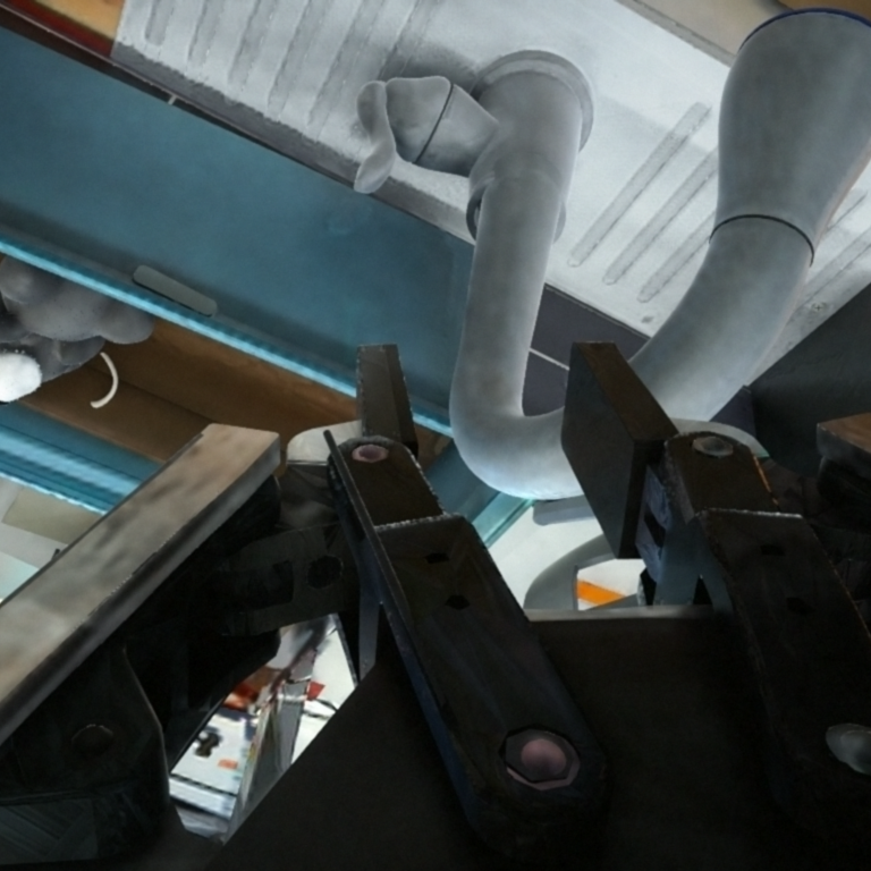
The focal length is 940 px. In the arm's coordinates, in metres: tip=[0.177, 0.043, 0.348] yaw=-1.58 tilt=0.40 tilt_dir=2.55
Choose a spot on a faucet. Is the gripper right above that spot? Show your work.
Faucet: at (529, 115)
Going straight down, the gripper lands: above the image
Gap right in the image ≈ 0.003 m
Gap up in the image ≈ -0.048 m
Image right, in the arm's axes = (cos(yaw), sin(yaw)) = (cos(-1.58), sin(-1.58)) = (-0.009, -1.000)
Image up, in the arm's axes = (-sin(yaw), cos(yaw)) = (1.000, -0.009)
Move = gap right × image right + gap up × image up = 0.003 × (-0.009, -1.000) + (-0.048) × (1.000, -0.009) = (-0.048, -0.003) m
New position = tip + move = (0.177, 0.043) + (-0.048, -0.003) = (0.129, 0.040) m
Length of the move = √((-0.048)² + (-0.003)²) = 0.048 m
Lined up (within 0.02 m)? 0.048 ≥ 0.02, so no
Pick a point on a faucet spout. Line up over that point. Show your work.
Faucet spout: at (764, 234)
Going straight down, the gripper lands: above the image
Gap right in the image ≈ 0.050 m
Gap up in the image ≈ 0.010 m, ignoring height (the point only appears below the landing spot because of the viewpoint)
Image right, in the arm's axes = (cos(yaw), sin(yaw)) = (cos(-1.58), sin(-1.58)) = (-0.009, -1.000)
Image up, in the arm's axes = (-sin(yaw), cos(yaw)) = (1.000, -0.009)
Move = gap right × image right + gap up × image up = 0.050 × (-0.009, -1.000) + 0.010 × (1.000, -0.009) = (0.010, -0.050) m
New position = tip + move = (0.177, 0.043) + (0.010, -0.050) = (0.187, -0.007) m
Length of the move = √(0.010² + (-0.050)²) = 0.051 m
Already lined up (within 0.02 m)? 0.051 ≥ 0.02, so no
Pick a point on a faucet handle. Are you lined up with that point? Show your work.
Faucet handle: at (396, 113)
Going straight down, the gripper lands: above the image
Gap right in the image ≈ -0.042 m
Gap up in the image ≈ -0.045 m
Image right, in the arm's axes = (cos(yaw), sin(yaw)) = (cos(-1.58), sin(-1.58)) = (-0.009, -1.000)
Image up, in the arm's axes = (-sin(yaw), cos(yaw)) = (1.000, -0.009)
Move = gap right × image right + gap up × image up = -0.042 × (-0.009, -1.000) + (-0.045) × (1.000, -0.009) = (-0.045, 0.042) m
New position = tip + move = (0.177, 0.043) + (-0.045, 0.042) = (0.132, 0.085) m
Length of the move = √((-0.045)² + 0.042²) = 0.062 m
Lined up (within 0.02 m)? 0.062 ≥ 0.02, so no
